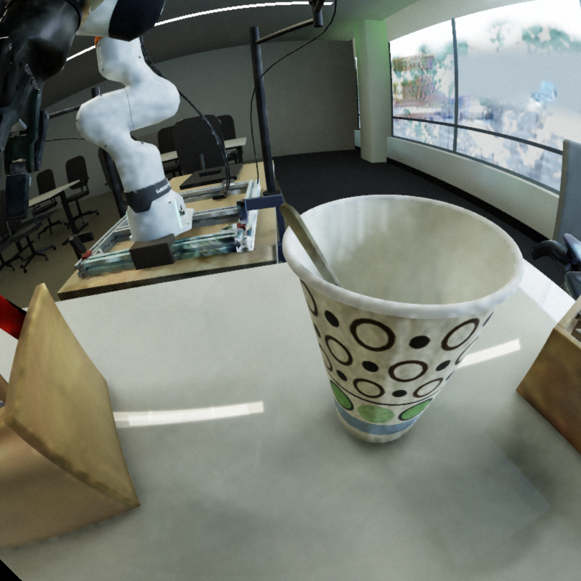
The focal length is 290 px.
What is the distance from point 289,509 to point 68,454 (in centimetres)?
10.6

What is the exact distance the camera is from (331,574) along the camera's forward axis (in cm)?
8.5

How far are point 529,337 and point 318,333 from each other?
0.663 ft

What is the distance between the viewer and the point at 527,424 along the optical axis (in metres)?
0.122

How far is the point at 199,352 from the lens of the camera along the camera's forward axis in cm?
21.4

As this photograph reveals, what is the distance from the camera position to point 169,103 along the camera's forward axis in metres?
0.511

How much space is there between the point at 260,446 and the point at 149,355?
0.406 feet

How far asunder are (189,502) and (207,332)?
0.140m

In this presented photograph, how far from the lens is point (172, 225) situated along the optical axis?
0.652 m

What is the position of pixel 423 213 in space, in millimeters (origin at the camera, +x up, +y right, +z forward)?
(36, 63, 123)

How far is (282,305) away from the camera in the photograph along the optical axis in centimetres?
25.3

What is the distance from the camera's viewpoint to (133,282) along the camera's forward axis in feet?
1.975

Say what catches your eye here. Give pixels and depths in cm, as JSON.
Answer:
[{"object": "wooden tea box", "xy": [66, 443], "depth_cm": 8.4}, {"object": "white paper cup", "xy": [387, 377], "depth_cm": 8.8}, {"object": "wooden stirrer", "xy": [294, 221], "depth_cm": 6.8}]

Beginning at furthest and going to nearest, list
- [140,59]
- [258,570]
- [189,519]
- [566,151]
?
[566,151] > [140,59] > [189,519] > [258,570]

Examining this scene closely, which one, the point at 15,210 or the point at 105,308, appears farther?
the point at 105,308

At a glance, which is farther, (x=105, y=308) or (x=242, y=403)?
(x=105, y=308)

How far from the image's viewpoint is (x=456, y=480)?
11.1 centimetres

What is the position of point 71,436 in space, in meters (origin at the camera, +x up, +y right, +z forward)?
(-0.067, -0.099, 0.092)
